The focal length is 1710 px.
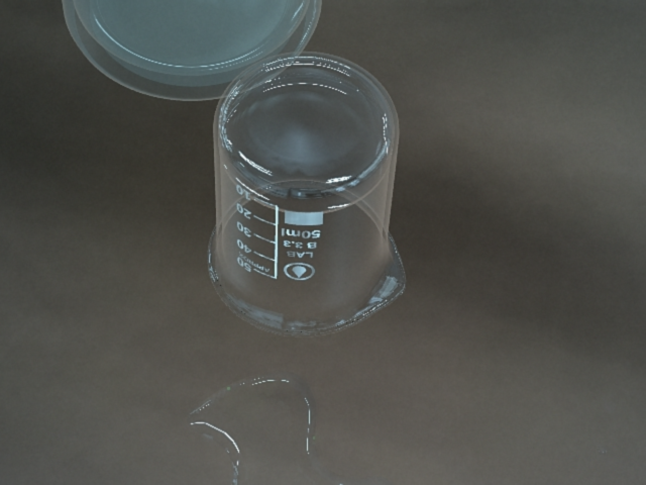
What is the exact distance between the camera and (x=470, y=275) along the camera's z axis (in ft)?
1.459

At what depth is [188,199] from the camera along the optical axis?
45.5 centimetres

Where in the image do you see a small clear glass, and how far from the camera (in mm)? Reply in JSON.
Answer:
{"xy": [274, 165], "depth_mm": 388}

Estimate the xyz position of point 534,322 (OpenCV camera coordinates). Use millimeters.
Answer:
(54, 20, 437)

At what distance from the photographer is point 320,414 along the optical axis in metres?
0.420

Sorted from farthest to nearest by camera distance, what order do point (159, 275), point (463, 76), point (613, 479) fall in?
point (463, 76), point (159, 275), point (613, 479)

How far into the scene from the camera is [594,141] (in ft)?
1.544

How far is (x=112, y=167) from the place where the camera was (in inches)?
18.12

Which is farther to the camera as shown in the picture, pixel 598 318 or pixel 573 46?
pixel 573 46

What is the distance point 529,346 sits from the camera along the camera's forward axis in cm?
43.3

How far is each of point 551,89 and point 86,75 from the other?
0.130 m

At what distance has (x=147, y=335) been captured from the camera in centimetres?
43.1

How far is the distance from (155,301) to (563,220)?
11.0 centimetres

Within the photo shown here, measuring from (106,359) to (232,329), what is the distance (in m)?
0.032

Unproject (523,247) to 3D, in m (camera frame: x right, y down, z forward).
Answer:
(0.053, 0.001, 0.450)

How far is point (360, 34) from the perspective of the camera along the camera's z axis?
48.9 centimetres

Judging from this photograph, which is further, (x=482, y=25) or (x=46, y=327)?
(x=482, y=25)

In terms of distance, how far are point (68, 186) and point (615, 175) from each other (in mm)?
147
